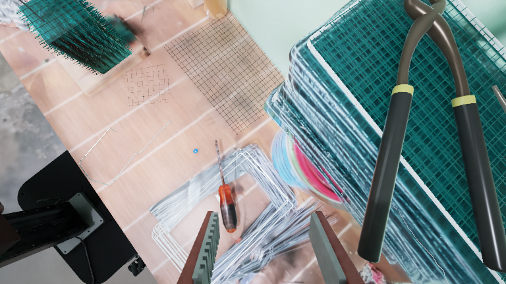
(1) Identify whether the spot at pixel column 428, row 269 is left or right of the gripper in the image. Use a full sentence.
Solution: To reach the spot at pixel column 428, row 269, the hand has to go right.
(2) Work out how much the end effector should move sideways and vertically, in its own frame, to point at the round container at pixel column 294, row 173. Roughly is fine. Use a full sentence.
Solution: To line the gripper up with the round container at pixel column 294, row 173 in its own frame, it should move 6 centimeters to the right and 5 centimeters down.
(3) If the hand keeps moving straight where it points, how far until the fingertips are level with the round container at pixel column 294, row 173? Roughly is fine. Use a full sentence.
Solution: The axial distance from the jaws to the round container is 16 centimeters.
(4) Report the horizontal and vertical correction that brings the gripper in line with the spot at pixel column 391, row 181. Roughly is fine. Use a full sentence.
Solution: To face the spot at pixel column 391, row 181 head-on, the hand should translate 9 centimeters to the right and 2 centimeters up.
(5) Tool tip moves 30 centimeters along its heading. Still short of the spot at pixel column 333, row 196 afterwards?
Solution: Nope
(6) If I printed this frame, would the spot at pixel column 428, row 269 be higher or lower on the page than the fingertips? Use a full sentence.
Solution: In the frame, the spot at pixel column 428, row 269 appears lower than the fingertips.
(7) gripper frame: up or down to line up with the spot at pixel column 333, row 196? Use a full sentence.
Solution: For pointing at the spot at pixel column 333, row 196, the required vertical shift in the end effector's frame is down.
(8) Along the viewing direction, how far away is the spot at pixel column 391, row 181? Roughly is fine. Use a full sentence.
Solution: The spot at pixel column 391, row 181 lies at roughly 13 centimeters from the camera.
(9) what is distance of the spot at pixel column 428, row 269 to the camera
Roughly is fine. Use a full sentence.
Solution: The camera is separated from the spot at pixel column 428, row 269 by 18 centimeters.
